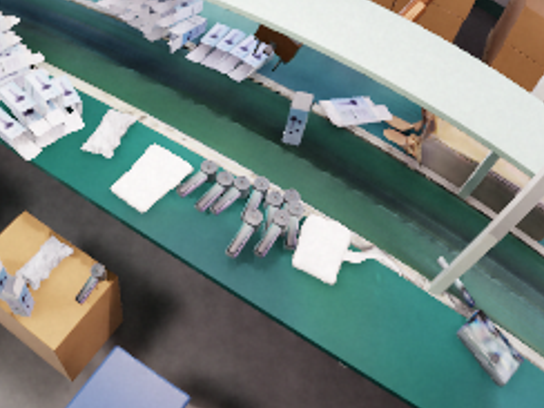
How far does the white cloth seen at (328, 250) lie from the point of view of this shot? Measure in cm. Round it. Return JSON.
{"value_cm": 137}
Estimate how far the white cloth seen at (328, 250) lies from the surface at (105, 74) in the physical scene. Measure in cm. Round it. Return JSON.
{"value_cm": 103}
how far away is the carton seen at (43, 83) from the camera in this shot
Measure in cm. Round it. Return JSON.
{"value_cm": 141}
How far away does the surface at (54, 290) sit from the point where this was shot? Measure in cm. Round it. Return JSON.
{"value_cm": 145}
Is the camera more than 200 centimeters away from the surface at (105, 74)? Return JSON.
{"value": false}
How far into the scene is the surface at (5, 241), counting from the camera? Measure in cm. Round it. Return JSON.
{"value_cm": 151}
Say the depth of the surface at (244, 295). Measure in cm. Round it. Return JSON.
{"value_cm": 126}
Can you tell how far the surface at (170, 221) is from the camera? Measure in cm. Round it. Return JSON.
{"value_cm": 134}
